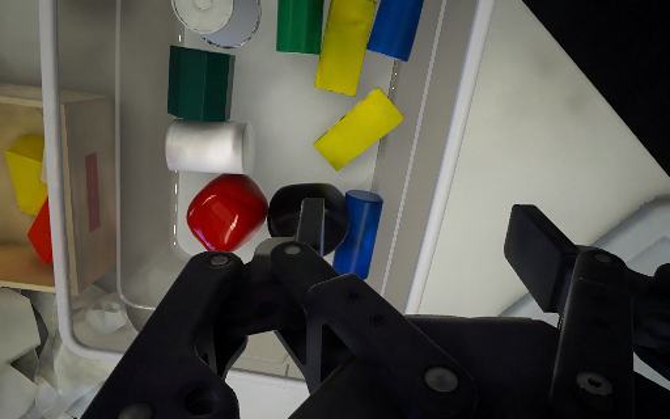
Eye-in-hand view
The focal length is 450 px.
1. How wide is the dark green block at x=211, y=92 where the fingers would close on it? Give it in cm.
4.0 cm
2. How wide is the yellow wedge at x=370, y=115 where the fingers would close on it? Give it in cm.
2.7 cm
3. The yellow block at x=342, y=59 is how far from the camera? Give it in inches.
11.8 in
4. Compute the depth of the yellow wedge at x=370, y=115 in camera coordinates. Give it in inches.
12.0 in
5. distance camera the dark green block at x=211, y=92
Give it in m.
0.291 m
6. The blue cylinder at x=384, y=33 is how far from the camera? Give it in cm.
28.3 cm
